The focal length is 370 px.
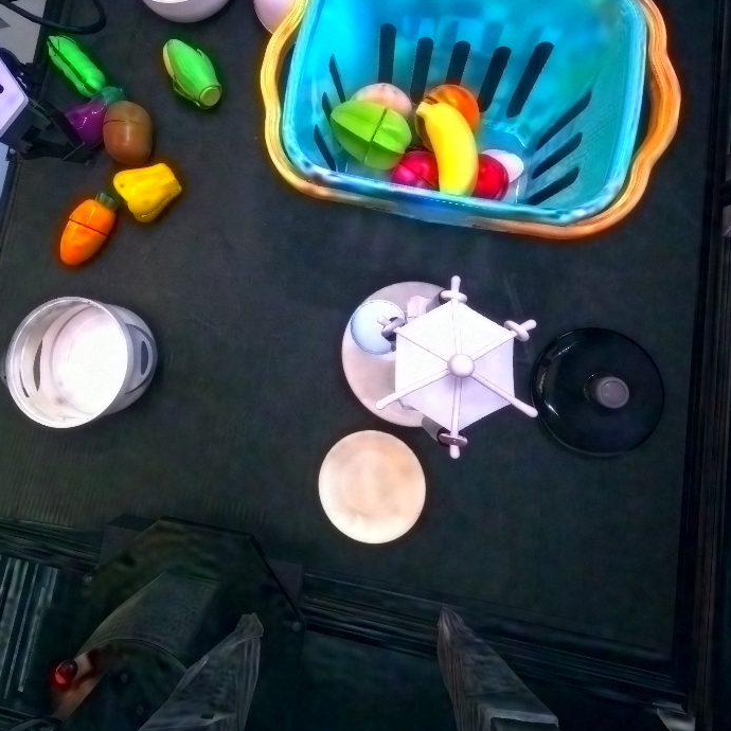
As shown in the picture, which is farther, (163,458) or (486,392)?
(163,458)

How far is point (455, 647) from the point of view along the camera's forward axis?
0.10 m

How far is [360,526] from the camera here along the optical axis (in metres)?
0.38

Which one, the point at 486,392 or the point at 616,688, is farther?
the point at 616,688

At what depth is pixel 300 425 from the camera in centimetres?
38.3

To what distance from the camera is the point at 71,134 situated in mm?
306

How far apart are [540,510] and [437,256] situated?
10.09 inches

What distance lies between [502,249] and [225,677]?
37.1 centimetres

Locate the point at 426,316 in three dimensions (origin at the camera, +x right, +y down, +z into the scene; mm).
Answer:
(29, -28, 182)

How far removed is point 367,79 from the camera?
0.32 meters

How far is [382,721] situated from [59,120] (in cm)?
62.1

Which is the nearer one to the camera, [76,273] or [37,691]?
[76,273]

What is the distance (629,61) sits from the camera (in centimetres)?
22.8

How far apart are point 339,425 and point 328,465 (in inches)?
1.49

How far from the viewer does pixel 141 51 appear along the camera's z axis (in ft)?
1.16

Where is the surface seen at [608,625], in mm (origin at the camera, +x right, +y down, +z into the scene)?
(212, 219, 391)

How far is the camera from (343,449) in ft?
1.23
